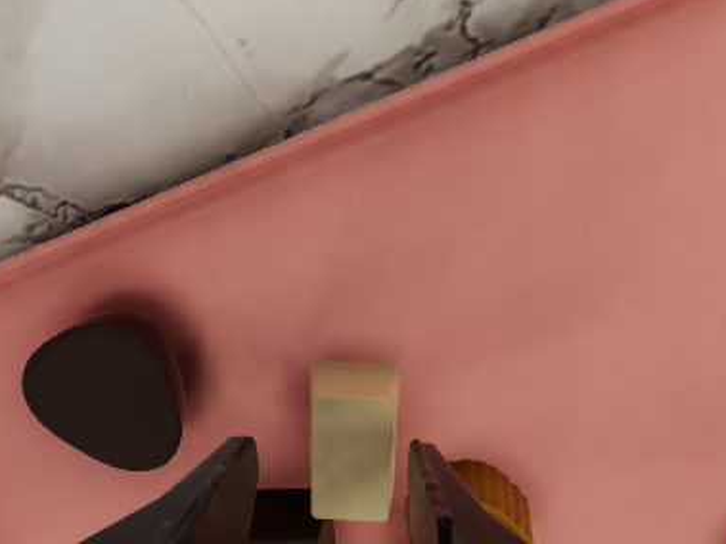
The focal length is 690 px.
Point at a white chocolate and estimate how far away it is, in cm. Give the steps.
Pixel: (338, 391)
Edges: (348, 520), (355, 362)
Span in the image = sqrt((355 - 348)**2 + (520 - 362)**2) = 158 px
True span ~ 3.7 cm
Distance = focal length * true span / span in the image = 690 * 3.7 / 158 = 16.2 cm
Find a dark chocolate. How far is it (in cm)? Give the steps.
Pixel: (96, 393)
Edges: (46, 341), (181, 431)
Span in the image = sqrt((181 - 46)**2 + (431 - 341)**2) = 162 px
True span ~ 3.5 cm
Distance = focal length * true span / span in the image = 690 * 3.5 / 162 = 14.9 cm
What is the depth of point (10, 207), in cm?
15.7
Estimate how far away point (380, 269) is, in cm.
15.3
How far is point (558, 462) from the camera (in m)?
0.168
